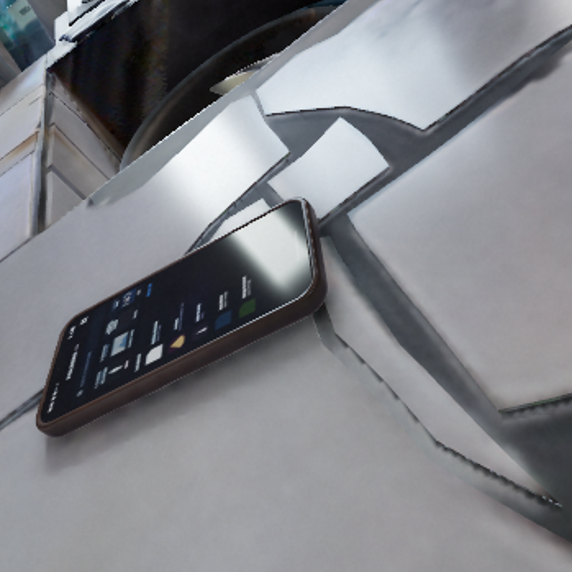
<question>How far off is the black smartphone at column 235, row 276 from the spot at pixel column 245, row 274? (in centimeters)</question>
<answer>0.7 cm</answer>
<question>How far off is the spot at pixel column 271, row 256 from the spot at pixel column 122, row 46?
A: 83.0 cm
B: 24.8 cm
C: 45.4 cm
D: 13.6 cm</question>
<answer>A</answer>
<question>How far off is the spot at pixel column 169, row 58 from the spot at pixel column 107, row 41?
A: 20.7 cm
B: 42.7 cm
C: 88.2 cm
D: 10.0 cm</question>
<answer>D</answer>
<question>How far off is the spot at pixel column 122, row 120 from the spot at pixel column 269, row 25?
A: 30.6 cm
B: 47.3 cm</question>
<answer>A</answer>
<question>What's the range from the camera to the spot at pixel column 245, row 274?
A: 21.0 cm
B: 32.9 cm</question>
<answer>B</answer>
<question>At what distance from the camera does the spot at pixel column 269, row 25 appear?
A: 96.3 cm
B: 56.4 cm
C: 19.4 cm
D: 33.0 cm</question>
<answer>A</answer>
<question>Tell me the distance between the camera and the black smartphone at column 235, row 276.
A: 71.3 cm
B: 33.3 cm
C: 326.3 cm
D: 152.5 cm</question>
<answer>B</answer>
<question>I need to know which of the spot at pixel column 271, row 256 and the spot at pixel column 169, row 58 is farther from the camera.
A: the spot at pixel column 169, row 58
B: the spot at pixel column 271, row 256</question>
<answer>A</answer>
